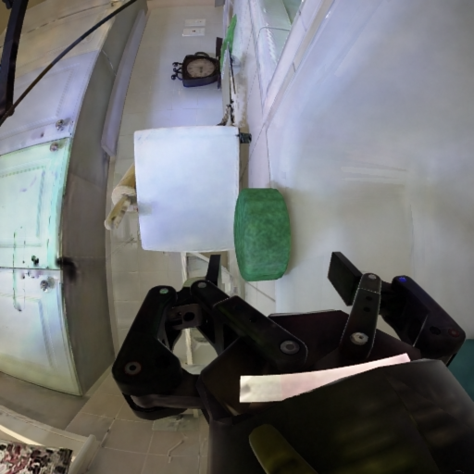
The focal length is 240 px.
the white box near <177, 172> range from camera (cm): 38.3
the green scouring sponge near <268, 260> distance from fingertips (cm): 3.4
claw tip to point <161, 179> distance (cm): 29.1
point <230, 195> relative to gripper (cm; use signs: + is right and down and forward): -3.4, -0.4, 25.4
Wrist-cam up/down from the gripper axis toward the white box near <177, 172>: up
wrist-cam TCP alignment to point <203, 358> (cm; count right and down as positive): -10.2, 36.1
fingertip-to-white box near <177, 172> lateral offset (cm; positive means right): -12.4
